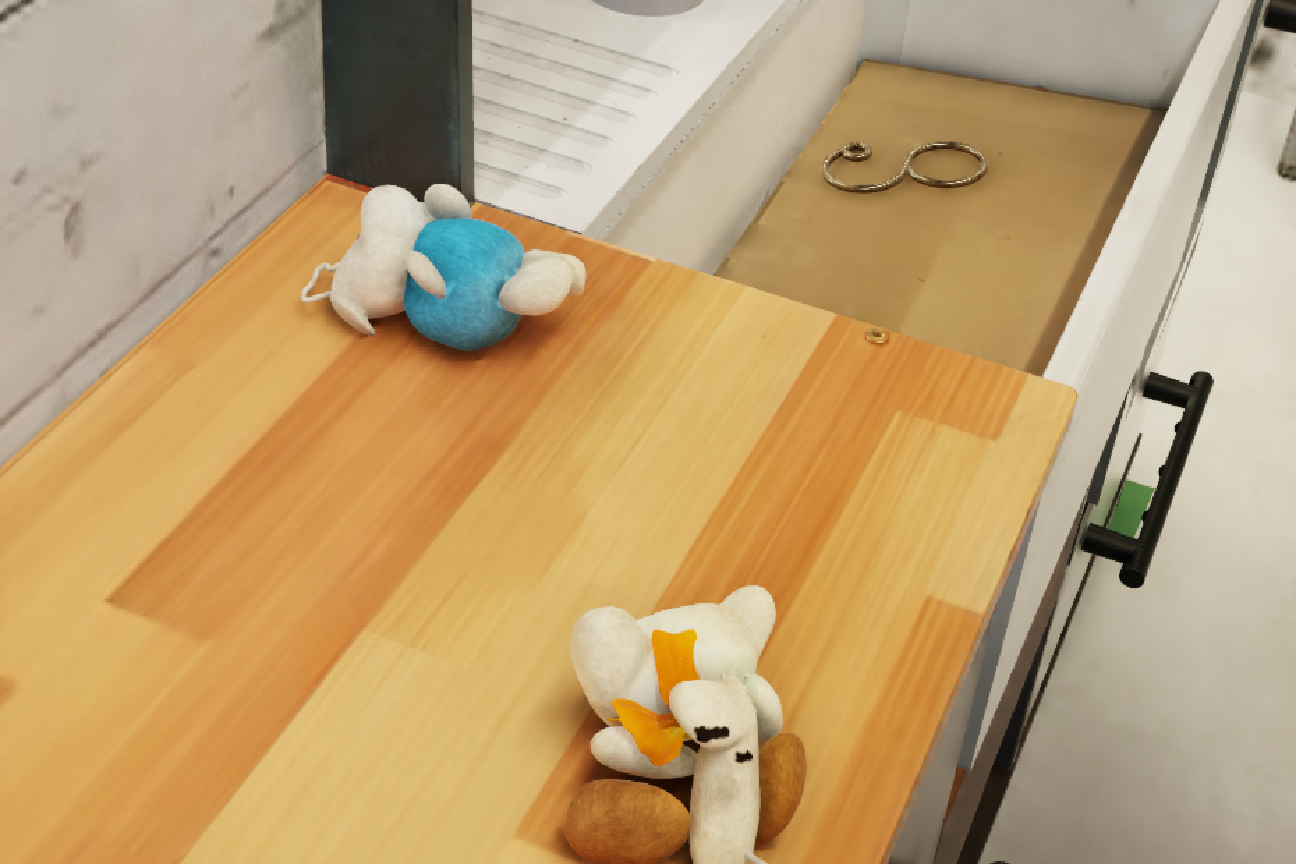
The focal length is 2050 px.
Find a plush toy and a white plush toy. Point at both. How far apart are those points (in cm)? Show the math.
Plush toy: pixel (397, 245), depth: about 58.1 cm
White plush toy: pixel (659, 698), depth: about 46.2 cm
Gap across the image: about 13.3 cm
Depth gap = 58.1 - 46.2 = 11.9 cm
Straight-line distance = sqrt(gap across the image^2 + depth gap^2) = sqrt(13.3^2 + 11.9^2) = 17.8 cm
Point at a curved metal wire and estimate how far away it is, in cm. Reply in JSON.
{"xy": [831, 180], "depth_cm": 86.3}
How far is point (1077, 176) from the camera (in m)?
0.864
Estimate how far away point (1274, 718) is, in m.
1.314
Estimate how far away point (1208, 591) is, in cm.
140.4
